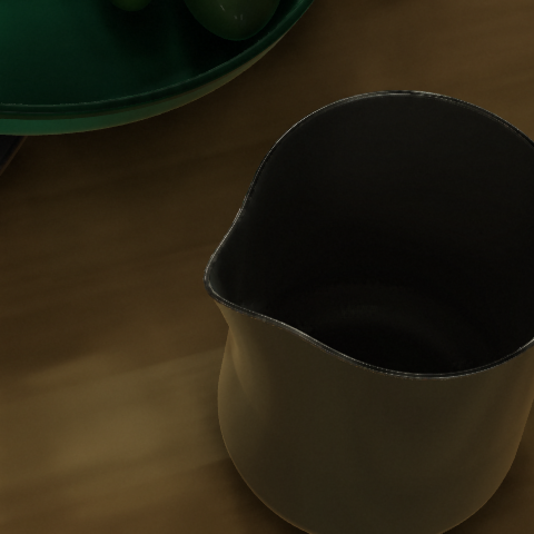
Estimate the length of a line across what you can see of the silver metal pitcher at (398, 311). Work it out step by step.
True size ≈ 9.9 cm
Edge pixels: (288, 521), (500, 118)
Size in the image = sqrt((500 - 288)^2 + (521 - 118)^2) = 455 px
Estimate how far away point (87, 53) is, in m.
0.471
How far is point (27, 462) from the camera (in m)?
0.431
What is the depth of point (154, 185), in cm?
47.3
